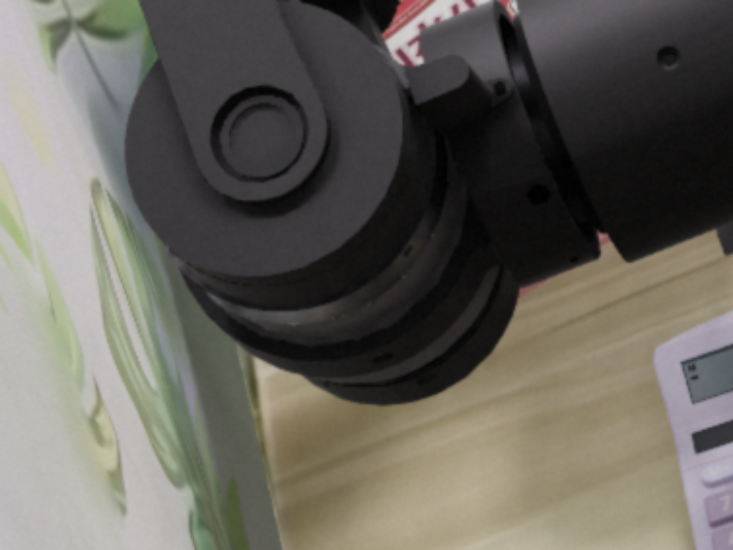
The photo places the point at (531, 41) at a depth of 1.63 meters.
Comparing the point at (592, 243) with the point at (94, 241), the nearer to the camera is the point at (592, 243).
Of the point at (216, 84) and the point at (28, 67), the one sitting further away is the point at (28, 67).
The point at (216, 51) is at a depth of 1.61 meters.
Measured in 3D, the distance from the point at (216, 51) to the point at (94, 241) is 0.67 meters.
